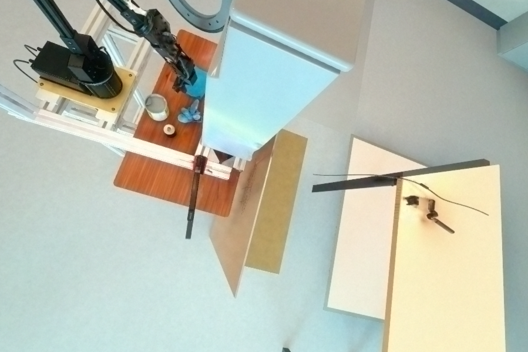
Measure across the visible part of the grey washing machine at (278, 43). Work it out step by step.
Real size: about 13.9 cm
Opposite edges: (225, 25), (351, 68)
Size in pixels = sqrt((351 - 225)^2 + (68 - 25)^2) = 133 px
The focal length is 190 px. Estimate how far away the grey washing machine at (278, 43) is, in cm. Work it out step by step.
Depth = focal length * real size / size in pixels = 190 * 13.9 / 133 = 19.9 cm
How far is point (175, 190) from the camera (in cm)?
60.4
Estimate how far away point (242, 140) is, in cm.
46.6
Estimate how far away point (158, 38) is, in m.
0.382
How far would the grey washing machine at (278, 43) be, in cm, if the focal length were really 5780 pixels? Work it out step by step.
Depth = focal length * real size / size in pixels = 5780 * 13.9 / 133 = 604.1 cm
